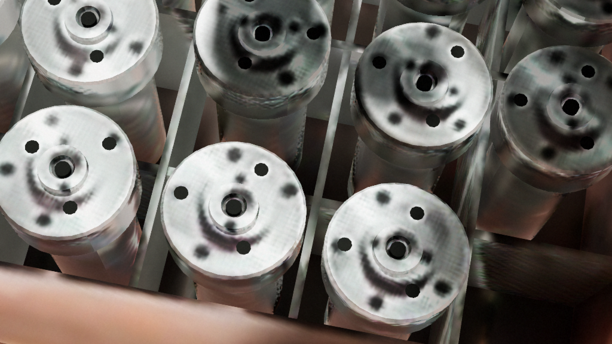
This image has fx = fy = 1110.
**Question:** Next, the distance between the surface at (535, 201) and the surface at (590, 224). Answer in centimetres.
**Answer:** 4.9 cm.

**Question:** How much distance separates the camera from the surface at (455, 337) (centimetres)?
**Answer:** 29.6 cm.

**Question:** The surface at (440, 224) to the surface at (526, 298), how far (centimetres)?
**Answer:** 9.2 cm.

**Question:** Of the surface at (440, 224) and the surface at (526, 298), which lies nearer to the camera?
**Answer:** The surface at (440, 224).

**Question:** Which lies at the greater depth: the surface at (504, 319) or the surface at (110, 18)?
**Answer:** The surface at (504, 319).

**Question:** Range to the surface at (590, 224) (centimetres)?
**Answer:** 35.5 cm.

